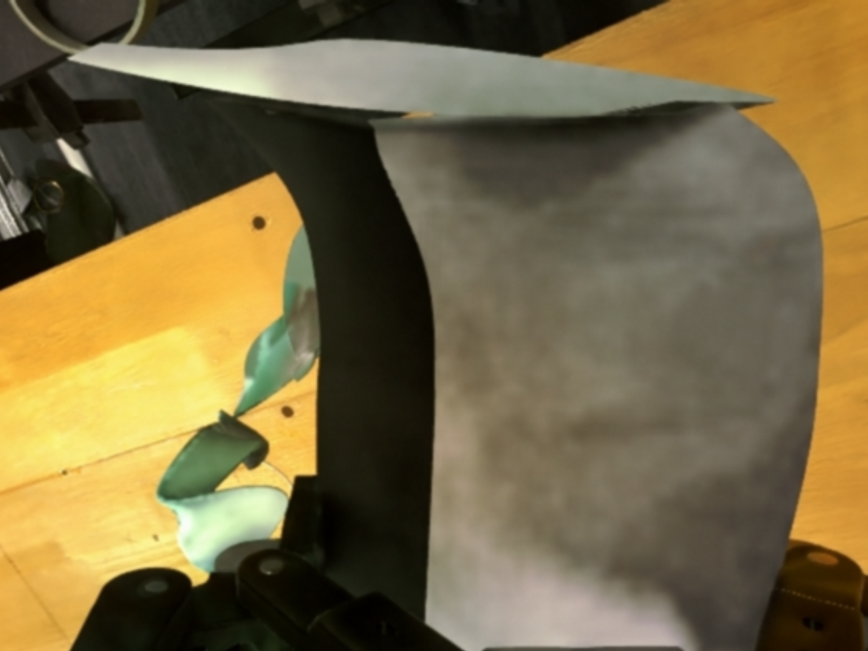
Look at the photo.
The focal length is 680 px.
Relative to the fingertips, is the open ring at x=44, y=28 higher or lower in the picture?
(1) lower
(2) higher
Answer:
(2)
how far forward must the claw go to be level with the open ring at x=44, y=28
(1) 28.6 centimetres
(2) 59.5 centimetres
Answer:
(1)
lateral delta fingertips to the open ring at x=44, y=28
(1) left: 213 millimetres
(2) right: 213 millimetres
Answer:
(1)
